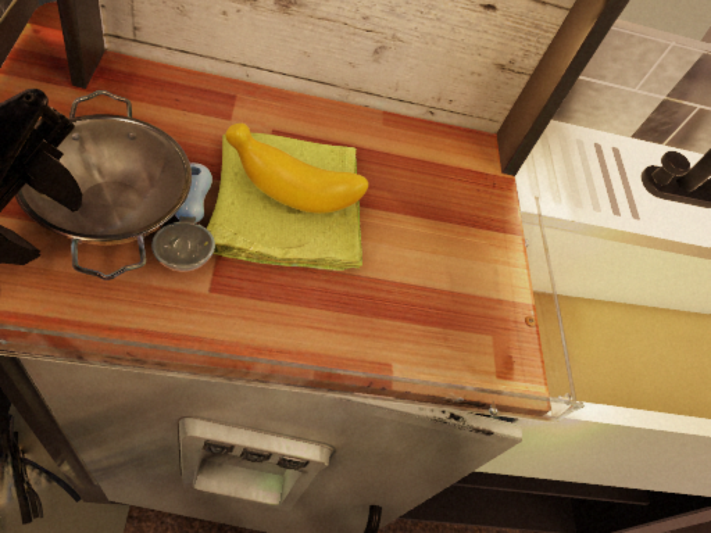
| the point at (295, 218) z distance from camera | 38.0cm |
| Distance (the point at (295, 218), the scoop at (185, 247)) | 7.3cm |
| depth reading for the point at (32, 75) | 40.2cm |
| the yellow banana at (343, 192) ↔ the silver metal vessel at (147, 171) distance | 12.9cm |
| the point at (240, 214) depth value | 37.1cm |
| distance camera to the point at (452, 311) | 37.7cm |
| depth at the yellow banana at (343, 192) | 36.7cm |
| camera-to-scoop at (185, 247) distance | 35.2cm |
